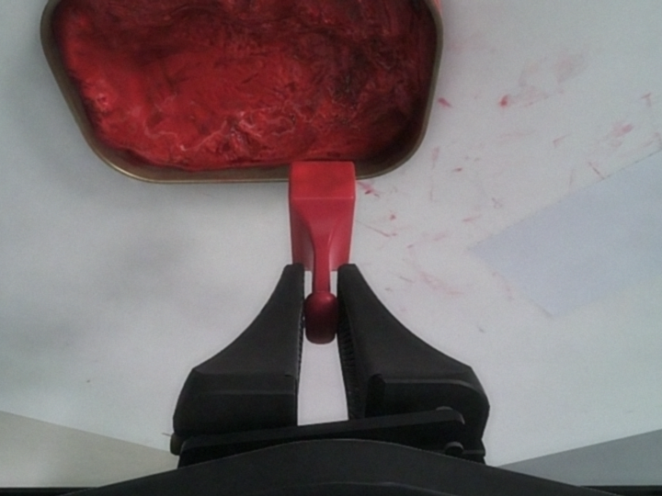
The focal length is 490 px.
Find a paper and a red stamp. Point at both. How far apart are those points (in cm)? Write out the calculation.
Paper: at (620, 225), depth ≈ 26.3 cm
Red stamp: at (327, 208), depth ≈ 15.5 cm
Offset in the image plane ≈ 16.1 cm
Depth offset = 26.3 - 15.5 = 10.8 cm
Total distance = √(offset in the image plane² + depth offset²) = √(16.1² + 10.8²) = 19.4 cm
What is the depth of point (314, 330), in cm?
14.7
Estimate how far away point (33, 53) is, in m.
0.19
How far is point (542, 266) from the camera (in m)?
0.29
